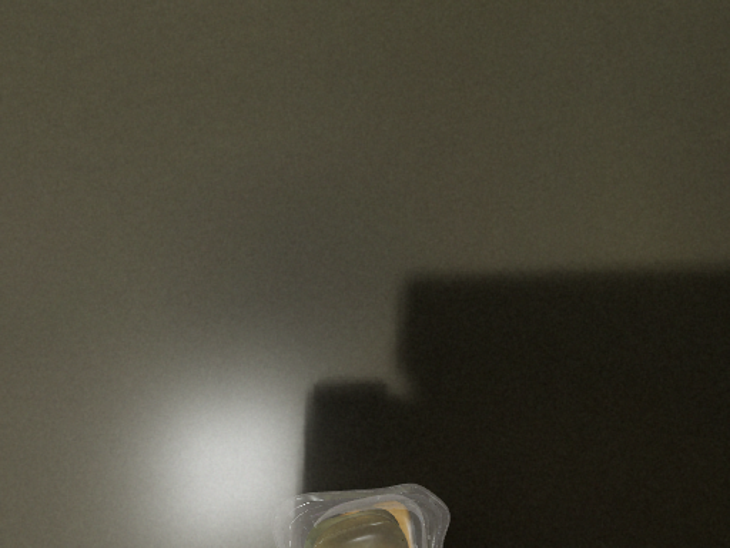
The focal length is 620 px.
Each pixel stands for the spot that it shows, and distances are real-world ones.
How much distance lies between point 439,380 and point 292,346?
1.76 inches

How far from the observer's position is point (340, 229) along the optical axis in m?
0.193

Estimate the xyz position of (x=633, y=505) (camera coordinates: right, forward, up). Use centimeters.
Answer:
(7.5, 17.5, -6.5)

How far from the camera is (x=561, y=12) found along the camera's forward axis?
204 mm

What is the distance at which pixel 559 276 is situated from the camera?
0.616ft

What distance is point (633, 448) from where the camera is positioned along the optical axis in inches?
6.99

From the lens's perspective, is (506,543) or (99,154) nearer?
(506,543)

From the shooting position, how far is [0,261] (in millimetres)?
194

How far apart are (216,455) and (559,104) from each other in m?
0.151

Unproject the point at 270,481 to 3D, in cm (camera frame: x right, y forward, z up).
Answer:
(-2.7, 17.9, -6.0)

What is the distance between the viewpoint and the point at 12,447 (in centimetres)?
18.3

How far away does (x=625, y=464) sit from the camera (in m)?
0.177

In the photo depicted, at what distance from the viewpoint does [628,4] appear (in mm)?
204

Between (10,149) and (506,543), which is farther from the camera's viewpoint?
(10,149)

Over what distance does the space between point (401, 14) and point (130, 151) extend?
9.9 cm

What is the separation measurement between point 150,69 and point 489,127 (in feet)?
0.370

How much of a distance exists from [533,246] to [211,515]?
123mm

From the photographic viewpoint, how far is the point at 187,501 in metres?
0.179

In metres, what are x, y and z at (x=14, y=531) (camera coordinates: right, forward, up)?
(-0.100, 0.178, -0.074)

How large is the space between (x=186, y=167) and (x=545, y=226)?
0.114 meters
